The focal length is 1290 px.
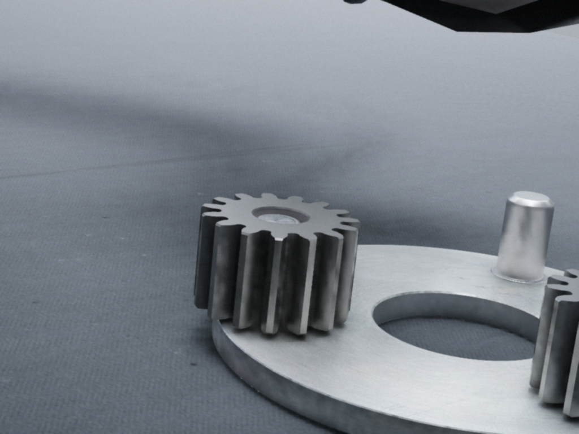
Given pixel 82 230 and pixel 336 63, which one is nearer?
pixel 82 230

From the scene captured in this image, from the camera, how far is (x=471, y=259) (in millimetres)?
409

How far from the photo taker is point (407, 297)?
373 millimetres

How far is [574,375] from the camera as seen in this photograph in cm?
29.4

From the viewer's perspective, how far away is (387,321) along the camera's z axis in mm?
370

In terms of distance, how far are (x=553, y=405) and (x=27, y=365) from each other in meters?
0.127

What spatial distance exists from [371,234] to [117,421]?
0.590 feet

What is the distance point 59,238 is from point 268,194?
88 mm

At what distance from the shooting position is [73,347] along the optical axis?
329mm

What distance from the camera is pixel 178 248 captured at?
0.416m

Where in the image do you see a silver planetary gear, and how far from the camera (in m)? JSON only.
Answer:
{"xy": [228, 281], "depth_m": 0.331}

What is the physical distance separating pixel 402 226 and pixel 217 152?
111 mm

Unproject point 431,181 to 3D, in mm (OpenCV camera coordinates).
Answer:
(59, -15, 537)

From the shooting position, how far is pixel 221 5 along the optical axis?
101.5 centimetres

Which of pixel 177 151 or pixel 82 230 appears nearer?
pixel 82 230

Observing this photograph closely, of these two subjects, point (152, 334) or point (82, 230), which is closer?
point (152, 334)

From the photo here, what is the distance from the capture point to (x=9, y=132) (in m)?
0.543

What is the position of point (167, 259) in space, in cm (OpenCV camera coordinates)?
(-3.8, 1.3, 40.4)
